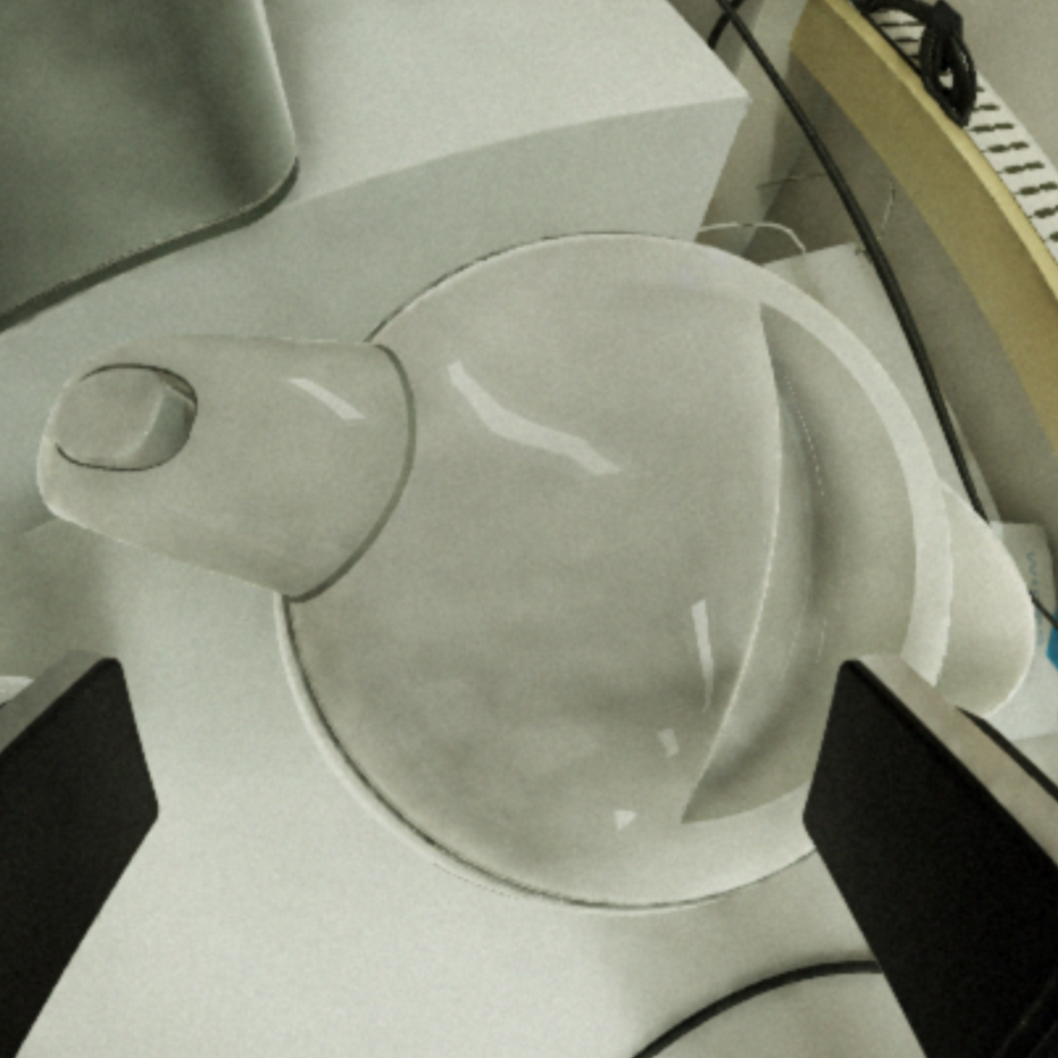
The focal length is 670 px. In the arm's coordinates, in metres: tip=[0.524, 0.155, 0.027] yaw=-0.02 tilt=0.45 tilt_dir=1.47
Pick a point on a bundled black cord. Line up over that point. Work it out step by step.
Bundled black cord: at (943, 48)
Where the gripper would land: (472, 714)
Gap right in the image ≈ 0.205 m
Gap up in the image ≈ 0.257 m
Image right, in the arm's axes = (cos(yaw), sin(yaw)) = (cos(-0.02), sin(-0.02)) = (1.000, -0.020)
Image up, in the arm's axes = (-sin(yaw), cos(yaw)) = (0.020, 1.000)
Move = gap right * image right + gap up * image up = 0.205 * (1.000, -0.020) + 0.257 * (0.020, 1.000) = (0.210, 0.253) m
New position = tip + move = (0.524, 0.155) + (0.210, 0.253) = (0.734, 0.408) m
Length of the move = sqrt(0.210^2 + 0.253^2) = 0.329 m
Lined up before moving (within 0.02 m)? 0.329 >= 0.02, so no
